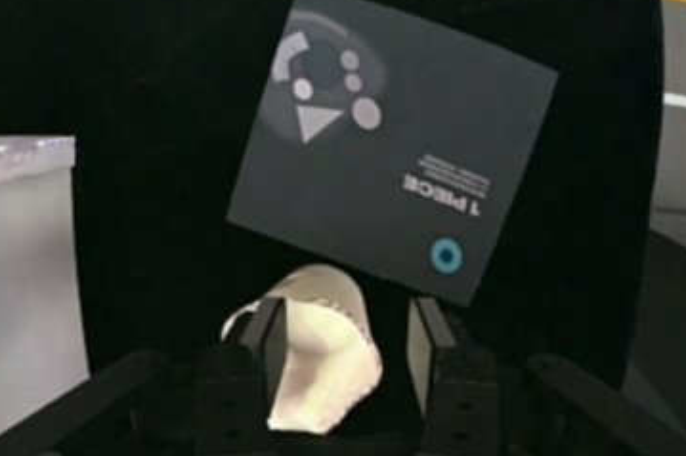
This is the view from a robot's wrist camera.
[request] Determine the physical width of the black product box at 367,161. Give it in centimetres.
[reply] 10.5
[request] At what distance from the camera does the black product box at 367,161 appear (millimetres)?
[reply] 190
